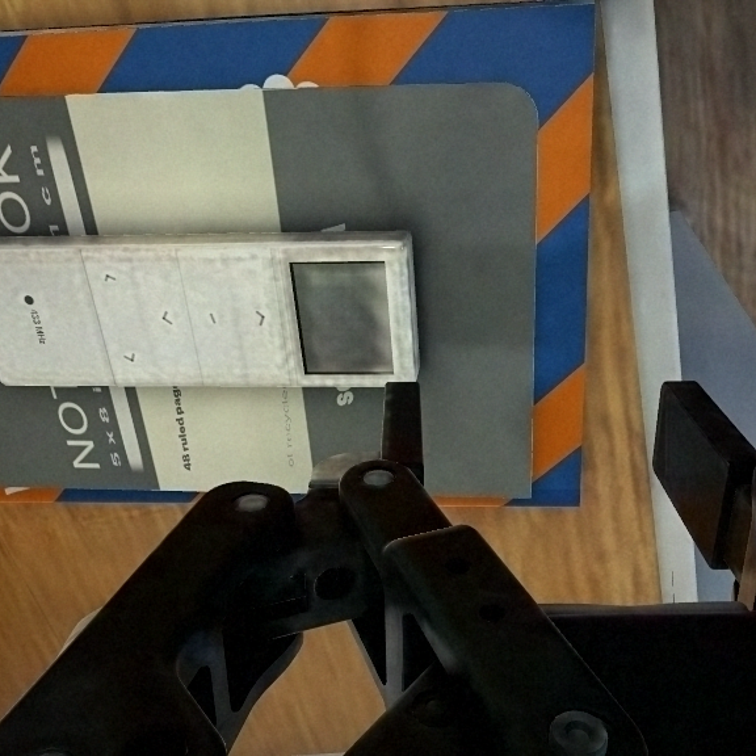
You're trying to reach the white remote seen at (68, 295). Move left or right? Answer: Left
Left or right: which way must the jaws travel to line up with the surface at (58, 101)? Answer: Left
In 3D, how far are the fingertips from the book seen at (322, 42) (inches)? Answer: Roughly 4.5 in
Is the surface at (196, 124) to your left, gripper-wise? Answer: Yes
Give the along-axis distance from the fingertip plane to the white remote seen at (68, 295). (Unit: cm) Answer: Roughly 7.1 cm
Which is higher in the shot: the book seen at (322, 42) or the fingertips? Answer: The book seen at (322, 42)
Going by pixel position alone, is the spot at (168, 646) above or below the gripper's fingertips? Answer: Below
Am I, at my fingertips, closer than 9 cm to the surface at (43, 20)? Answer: No
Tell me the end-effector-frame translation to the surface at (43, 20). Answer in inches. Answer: 5.4 in left, 3.1 in up, 4.6 in forward
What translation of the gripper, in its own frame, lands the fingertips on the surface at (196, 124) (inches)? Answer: 3.3 in left, 2.1 in up, 3.0 in forward
